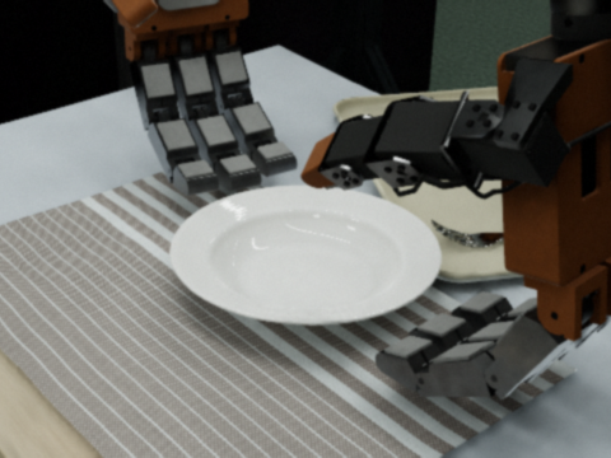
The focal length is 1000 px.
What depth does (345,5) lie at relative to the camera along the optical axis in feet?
7.327

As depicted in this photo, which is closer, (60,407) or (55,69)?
(60,407)

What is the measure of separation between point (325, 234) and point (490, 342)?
25.6 centimetres

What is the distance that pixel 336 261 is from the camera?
0.822 m

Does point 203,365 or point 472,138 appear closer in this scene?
point 472,138

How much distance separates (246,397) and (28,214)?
33.6 cm

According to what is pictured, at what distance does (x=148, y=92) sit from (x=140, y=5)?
0.530 ft

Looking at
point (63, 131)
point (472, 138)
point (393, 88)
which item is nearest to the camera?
point (472, 138)

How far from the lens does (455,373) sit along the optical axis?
623 millimetres

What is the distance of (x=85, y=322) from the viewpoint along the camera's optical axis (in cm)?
75.7

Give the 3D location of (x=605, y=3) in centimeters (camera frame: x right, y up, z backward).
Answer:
(15.1, 11.4, -50.6)

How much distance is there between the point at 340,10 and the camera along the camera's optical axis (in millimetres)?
2258

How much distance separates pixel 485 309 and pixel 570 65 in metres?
0.264

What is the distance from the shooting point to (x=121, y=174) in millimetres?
981

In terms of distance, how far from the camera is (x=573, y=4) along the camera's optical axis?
1.675ft

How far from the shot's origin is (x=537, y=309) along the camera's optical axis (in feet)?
1.827

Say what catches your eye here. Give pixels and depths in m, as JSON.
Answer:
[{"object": "white rimmed bowl", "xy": [301, 263], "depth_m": 0.816}, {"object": "fork", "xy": [489, 238], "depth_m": 0.866}]

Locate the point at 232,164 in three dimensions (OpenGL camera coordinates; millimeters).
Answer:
(-65, 57, -886)
